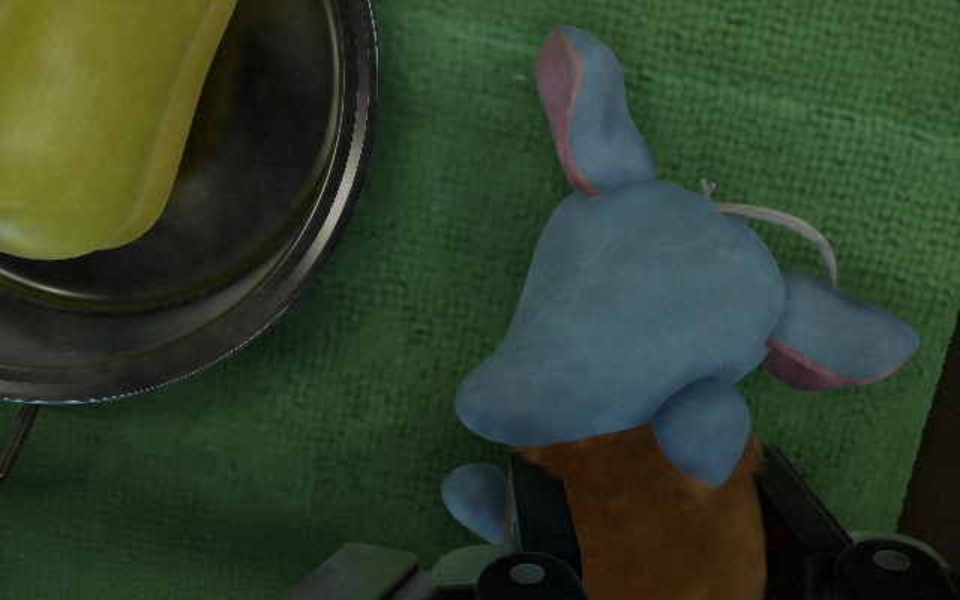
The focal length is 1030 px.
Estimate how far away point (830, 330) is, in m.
0.147
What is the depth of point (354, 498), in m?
0.195
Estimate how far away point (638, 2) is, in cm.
17.2
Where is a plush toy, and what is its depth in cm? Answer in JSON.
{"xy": [608, 279], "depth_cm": 14.2}
